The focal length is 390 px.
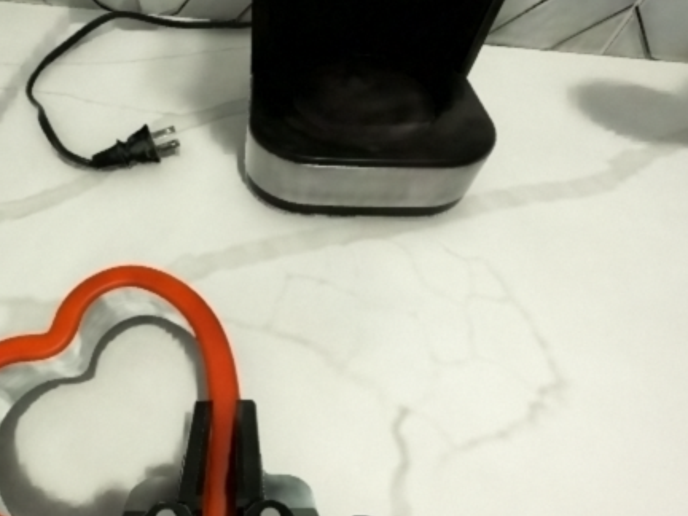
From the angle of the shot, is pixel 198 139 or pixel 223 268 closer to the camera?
pixel 223 268

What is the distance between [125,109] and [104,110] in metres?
0.016

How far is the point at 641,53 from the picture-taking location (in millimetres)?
432

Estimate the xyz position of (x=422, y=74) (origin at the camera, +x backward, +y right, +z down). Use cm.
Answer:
(-27.5, 4.5, -12.1)

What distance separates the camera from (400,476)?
178 mm

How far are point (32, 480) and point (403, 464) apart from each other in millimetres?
155

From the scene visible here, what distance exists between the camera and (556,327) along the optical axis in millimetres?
240

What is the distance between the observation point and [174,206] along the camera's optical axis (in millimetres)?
231

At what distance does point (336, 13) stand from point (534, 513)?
0.286m

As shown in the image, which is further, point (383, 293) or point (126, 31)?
point (126, 31)

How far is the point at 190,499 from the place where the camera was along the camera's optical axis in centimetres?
8.8

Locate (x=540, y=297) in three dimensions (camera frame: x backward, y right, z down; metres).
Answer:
(-0.249, 0.097, 0.020)

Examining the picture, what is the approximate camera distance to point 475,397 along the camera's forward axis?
206mm

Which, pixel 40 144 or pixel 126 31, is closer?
pixel 40 144

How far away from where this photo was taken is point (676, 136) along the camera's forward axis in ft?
1.200

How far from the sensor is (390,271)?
23.7 cm

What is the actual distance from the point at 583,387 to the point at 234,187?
8.29 inches

